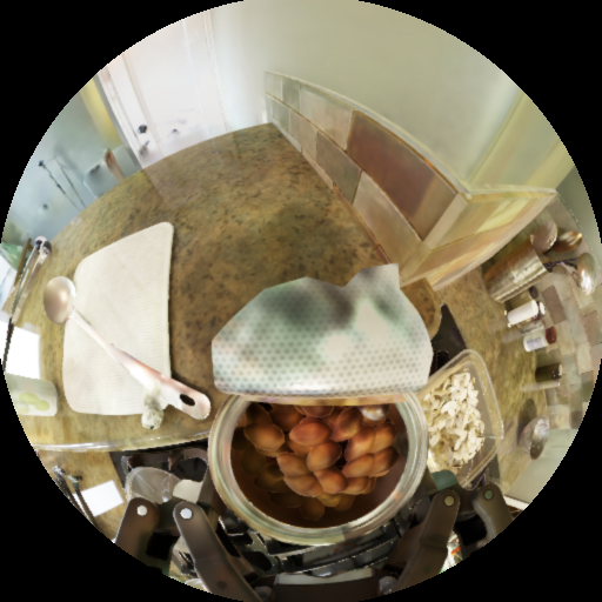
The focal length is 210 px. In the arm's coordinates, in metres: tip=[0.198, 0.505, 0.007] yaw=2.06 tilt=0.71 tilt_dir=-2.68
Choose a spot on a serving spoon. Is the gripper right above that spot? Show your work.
Serving spoon: pixel (167, 385)
Spot straight below the gripper: (314, 428)
Gap right in the image ≈ -0.120 m
Gap up in the image ≈ 0.015 m
Image right, in the arm's axes = (cos(yaw), sin(yaw)) = (cos(2.06), sin(2.06)) = (-0.470, 0.883)
Image up, in the arm's axes = (-sin(yaw), cos(yaw)) = (-0.883, -0.470)
Move = gap right × image right + gap up × image up = -0.120 × (-0.470, 0.883) + 0.015 × (-0.883, -0.470) = (0.043, -0.113) m
Goal = tip + move = (0.198, 0.505) + (0.043, -0.113) = (0.241, 0.392) m
Length of the move = √(0.043² + (-0.113)²) = 0.121 m
Lined up (within 0.02 m)? 0.121 ≥ 0.02, so no
